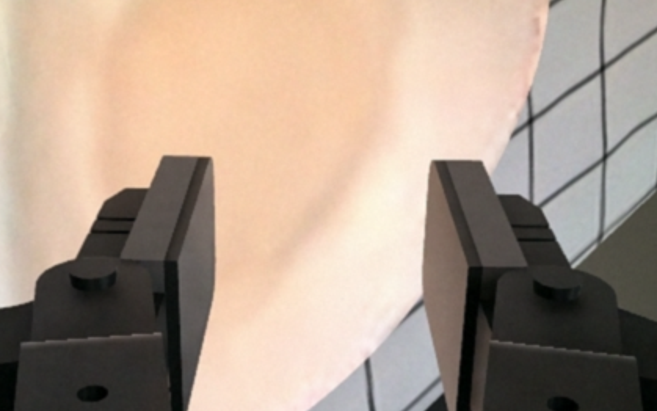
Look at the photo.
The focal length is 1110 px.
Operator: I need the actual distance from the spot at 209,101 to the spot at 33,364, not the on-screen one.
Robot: 182 mm
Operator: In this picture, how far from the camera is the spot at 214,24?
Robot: 262 mm
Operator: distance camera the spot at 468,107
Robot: 335 mm
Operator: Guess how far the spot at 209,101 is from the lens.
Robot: 268 mm
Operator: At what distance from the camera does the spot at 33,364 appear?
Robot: 90 mm
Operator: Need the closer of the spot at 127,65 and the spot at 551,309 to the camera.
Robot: The spot at 551,309
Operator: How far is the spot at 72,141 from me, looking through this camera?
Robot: 236 mm
